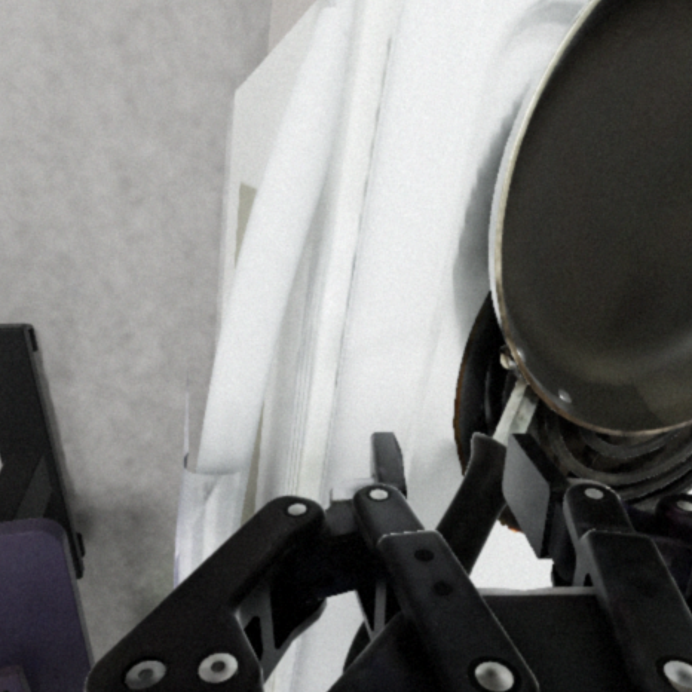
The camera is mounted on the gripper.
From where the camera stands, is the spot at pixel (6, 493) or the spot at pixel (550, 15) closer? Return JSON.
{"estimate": "spot at pixel (550, 15)"}
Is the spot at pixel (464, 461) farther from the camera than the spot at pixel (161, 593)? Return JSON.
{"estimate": false}
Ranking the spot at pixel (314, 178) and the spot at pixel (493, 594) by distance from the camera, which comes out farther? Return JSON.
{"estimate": "spot at pixel (314, 178)"}
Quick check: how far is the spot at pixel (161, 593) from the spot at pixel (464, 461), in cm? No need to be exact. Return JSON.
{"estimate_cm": 130}
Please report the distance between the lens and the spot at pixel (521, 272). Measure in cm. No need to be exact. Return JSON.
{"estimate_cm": 25}
